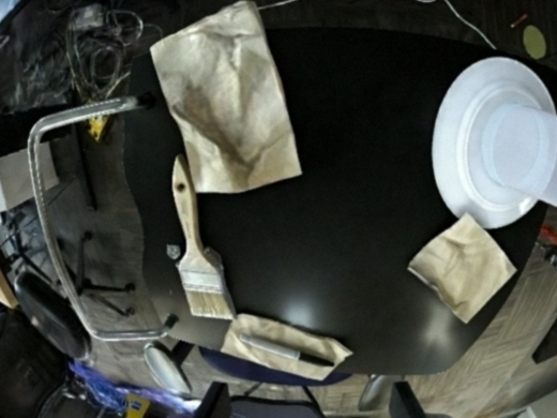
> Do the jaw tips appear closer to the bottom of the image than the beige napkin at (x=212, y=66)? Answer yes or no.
Yes.
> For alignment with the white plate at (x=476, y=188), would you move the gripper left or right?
For the white plate at (x=476, y=188), it's right.
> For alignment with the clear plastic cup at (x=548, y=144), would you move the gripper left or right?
For the clear plastic cup at (x=548, y=144), it's right.
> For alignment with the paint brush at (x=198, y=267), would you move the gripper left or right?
For the paint brush at (x=198, y=267), it's left.
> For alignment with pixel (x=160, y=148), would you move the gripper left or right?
For pixel (x=160, y=148), it's left.
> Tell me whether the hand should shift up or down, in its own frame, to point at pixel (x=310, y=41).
In the end effector's frame, the vertical direction toward pixel (x=310, y=41) is up.
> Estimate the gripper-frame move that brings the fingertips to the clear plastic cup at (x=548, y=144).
Go 17.6 centimetres right, 14.0 centimetres up and 1.8 centimetres forward.
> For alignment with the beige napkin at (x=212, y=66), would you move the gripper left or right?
For the beige napkin at (x=212, y=66), it's left.
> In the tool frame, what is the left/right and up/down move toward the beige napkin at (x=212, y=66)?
In the gripper's frame, pointing the fingers straight at the beige napkin at (x=212, y=66) calls for a shift of 8.5 centimetres left and 21.7 centimetres up.
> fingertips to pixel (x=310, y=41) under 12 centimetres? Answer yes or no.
no
